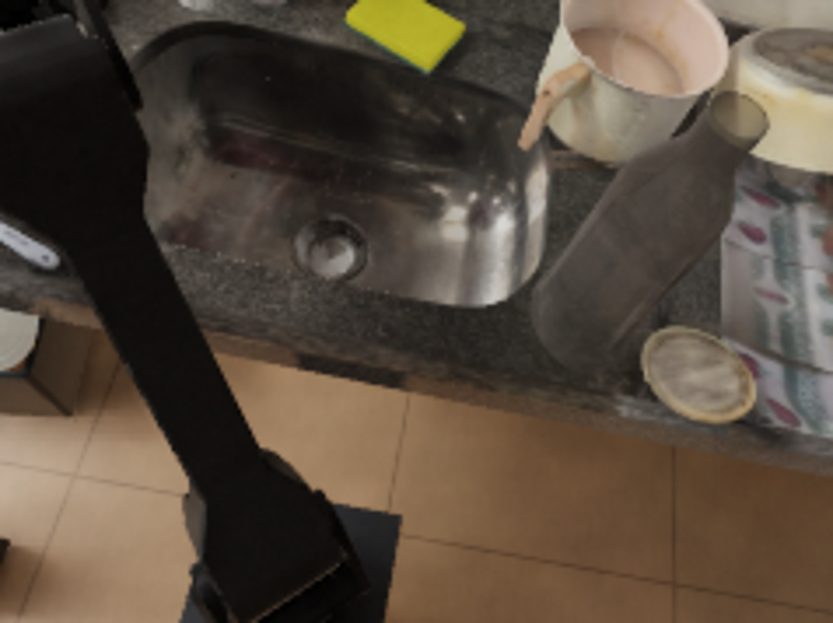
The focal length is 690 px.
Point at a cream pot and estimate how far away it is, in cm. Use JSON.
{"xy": [621, 40], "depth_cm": 73.9}
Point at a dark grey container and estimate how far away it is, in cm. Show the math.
Pixel: (684, 180)
Opposite edges: (605, 189), (696, 262)
Size in pixels = sqrt((696 - 605)**2 + (262 - 189)**2) = 117 px
Actual size ~ 7.7 cm
Distance = focal length * actual size / size in pixels = 690 * 7.7 / 117 = 45.4 cm
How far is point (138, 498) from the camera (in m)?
1.30
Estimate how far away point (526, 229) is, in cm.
82.0
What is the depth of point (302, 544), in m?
0.38
